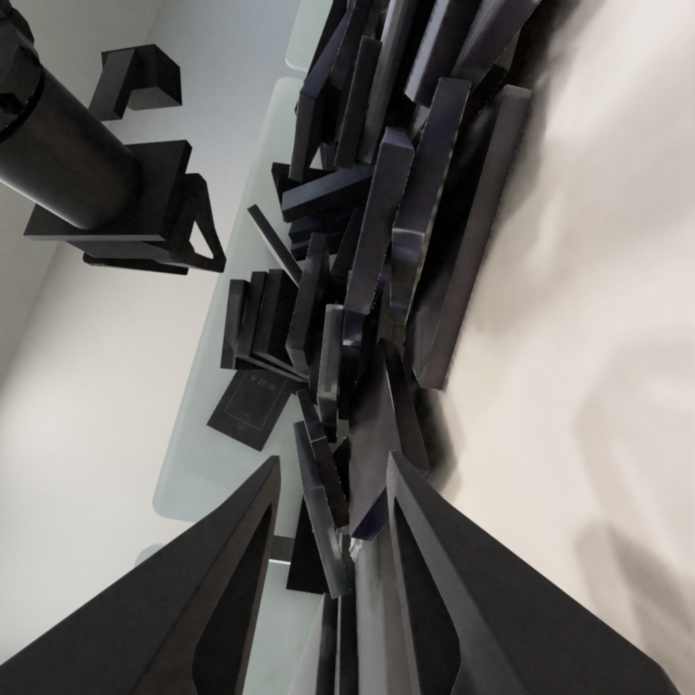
1. Which is the far one, the spot at pixel (x=454, y=104) or the spot at pixel (x=334, y=358)?
spot at pixel (x=334, y=358)
2. Check if the spot at pixel (x=131, y=53) is closer to camera than the flat black box at pixel (x=381, y=219). Return a boolean.
false
3. What is the distance between the camera and the spot at pixel (x=34, y=100), in centimetres? Leave out the unit.
13.7
4. Roughly how far is the spot at pixel (x=79, y=206) from the flat black box at pixel (x=381, y=219) in the actual scene, in centimetres? Leave out the unit.
16.4
5. Of the two, the spot at pixel (x=79, y=206) and the spot at pixel (x=49, y=219), which is closest to the camera?
spot at pixel (x=79, y=206)
6. Is the spot at pixel (x=384, y=376) nearer than 10 cm to the camera or not? Return a boolean.
false
7. How far does the spot at pixel (x=334, y=358) sit from the spot at pixel (x=454, y=104), in centimetres? Leave out the unit.
18.8
